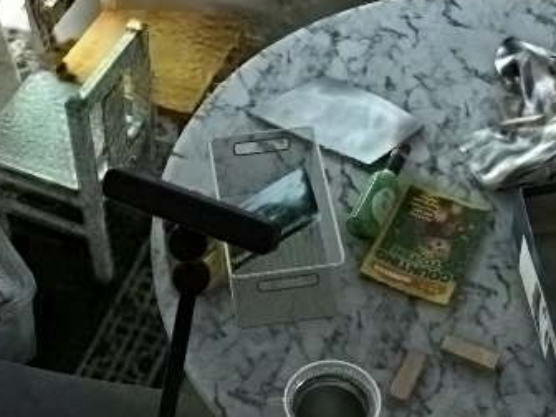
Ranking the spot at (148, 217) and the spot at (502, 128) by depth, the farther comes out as the spot at (148, 217).
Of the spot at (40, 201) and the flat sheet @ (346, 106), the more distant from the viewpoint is the spot at (40, 201).
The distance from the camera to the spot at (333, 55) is 2.21 metres.
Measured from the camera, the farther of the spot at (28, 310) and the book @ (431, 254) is the spot at (28, 310).
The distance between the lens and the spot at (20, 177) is 2.69 metres.
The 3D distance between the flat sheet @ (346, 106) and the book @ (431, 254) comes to 0.31 metres.
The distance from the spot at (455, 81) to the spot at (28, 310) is 0.97 metres.
